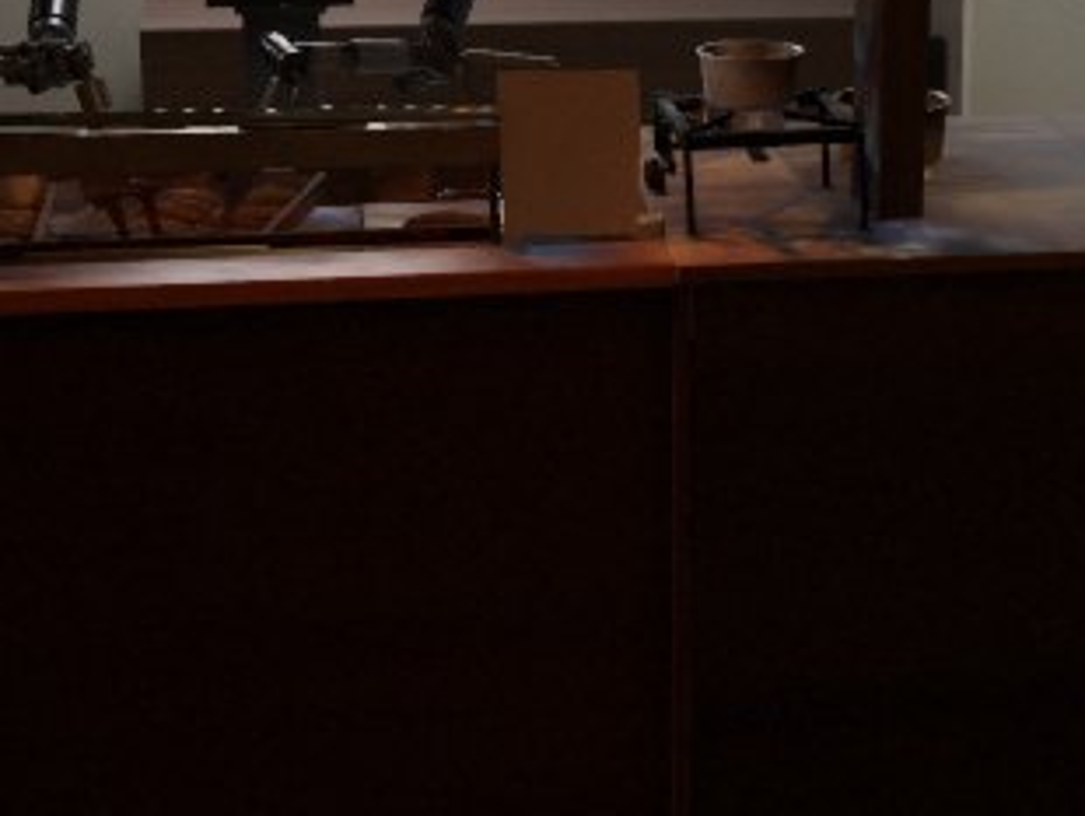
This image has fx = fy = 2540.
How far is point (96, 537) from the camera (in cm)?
394.6
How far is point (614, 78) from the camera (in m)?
4.020
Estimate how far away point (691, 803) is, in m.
4.261
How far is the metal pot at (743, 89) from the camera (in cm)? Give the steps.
Actual span ≈ 15.3 cm
Edge pixels: (704, 75), (797, 75)
Apparent span = 797 − 704 = 93 px
Distance from the camera = focal length × actual span / apparent span = 2540 × 15.3 / 93 = 417.9 cm
